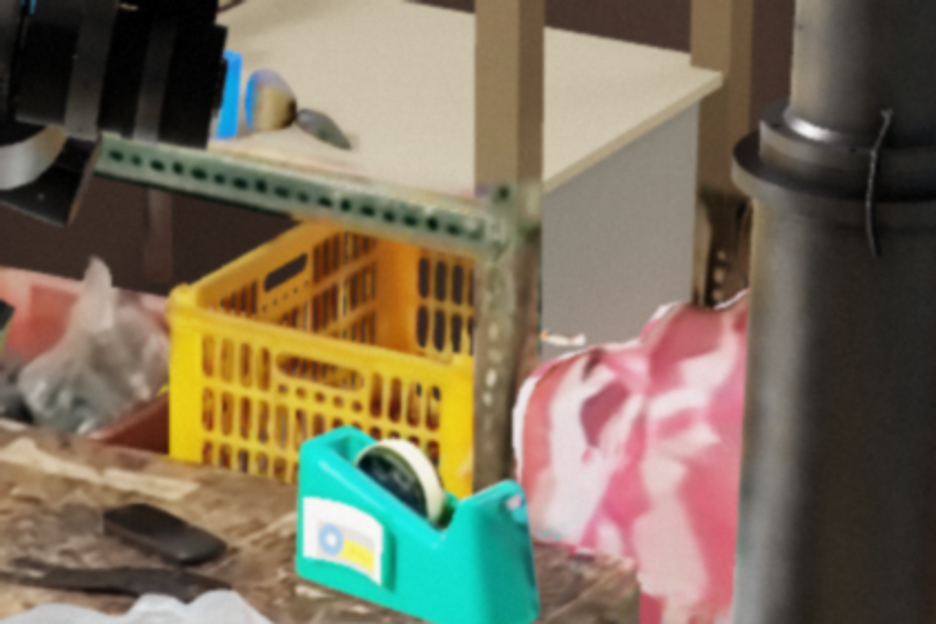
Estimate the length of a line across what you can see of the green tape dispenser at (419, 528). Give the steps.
True size: about 10.6 cm
Endpoints: (392, 608), (439, 474)
Apparent size = sqrt((439 - 392)^2 + (608 - 474)^2) = 142 px
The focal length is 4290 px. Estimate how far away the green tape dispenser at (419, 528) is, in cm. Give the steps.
Depth = focal length * true size / apparent size = 4290 * 10.6 / 142 = 320.2 cm
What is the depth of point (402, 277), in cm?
385.2
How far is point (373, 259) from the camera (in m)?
3.82
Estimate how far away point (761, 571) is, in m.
2.65
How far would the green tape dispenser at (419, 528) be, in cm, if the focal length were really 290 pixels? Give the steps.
Depth = focal length * true size / apparent size = 290 * 10.6 / 142 = 21.6 cm
